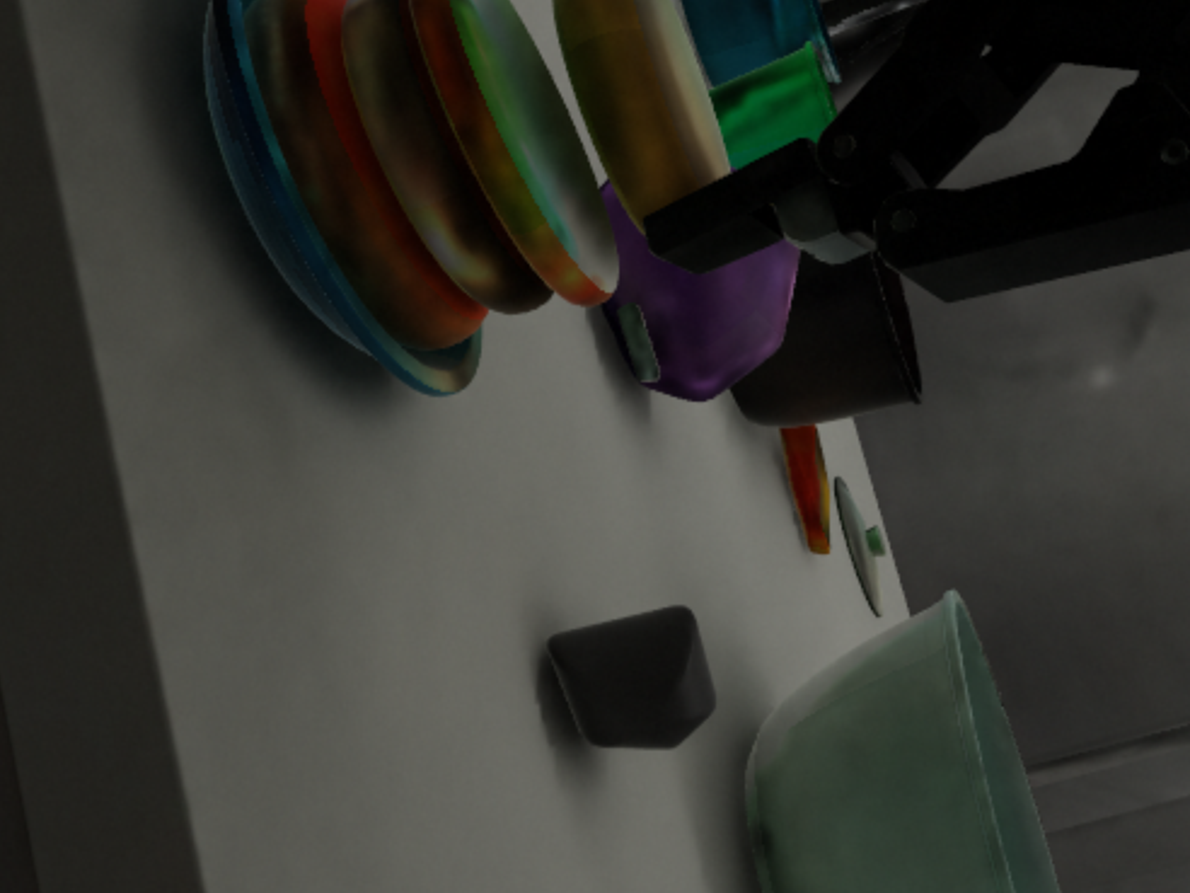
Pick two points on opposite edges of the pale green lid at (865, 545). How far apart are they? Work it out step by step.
Real span: about 7.7 cm
Edge pixels: (843, 479), (882, 596)
Apparent span = sqrt((882 - 843)^2 + (596 - 479)^2) = 123 px
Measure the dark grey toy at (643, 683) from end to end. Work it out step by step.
Real span: about 3.3 cm
Edge pixels: (568, 702), (708, 667)
Apparent span = sqrt((708 - 568)^2 + (702 - 667)^2) = 144 px
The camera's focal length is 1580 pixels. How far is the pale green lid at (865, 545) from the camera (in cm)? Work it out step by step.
Depth = focal length * real span / apparent span = 1580 * 7.7 / 123 = 98.9 cm
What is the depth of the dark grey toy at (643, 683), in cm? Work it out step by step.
Depth = focal length * real span / apparent span = 1580 * 3.3 / 144 = 36.2 cm
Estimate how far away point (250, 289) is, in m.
0.272
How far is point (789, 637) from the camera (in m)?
0.665
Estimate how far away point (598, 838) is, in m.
0.360
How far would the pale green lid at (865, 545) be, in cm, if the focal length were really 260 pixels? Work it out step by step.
Depth = focal length * real span / apparent span = 260 * 7.7 / 123 = 16.3 cm
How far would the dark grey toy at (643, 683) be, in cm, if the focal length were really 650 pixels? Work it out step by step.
Depth = focal length * real span / apparent span = 650 * 3.3 / 144 = 14.9 cm
